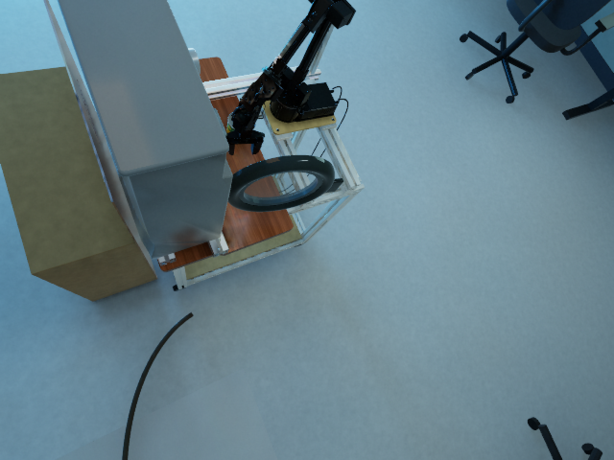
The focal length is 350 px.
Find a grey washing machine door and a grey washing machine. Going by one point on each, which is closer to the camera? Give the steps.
Grey washing machine door: pixel (279, 189), depth ≈ 79.6 cm
Grey washing machine: pixel (183, 145), depth ≈ 45.4 cm
Comparison: 45.4 < 79.6
Answer: grey washing machine
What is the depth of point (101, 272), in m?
1.12
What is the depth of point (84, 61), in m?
0.45
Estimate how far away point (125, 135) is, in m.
0.44
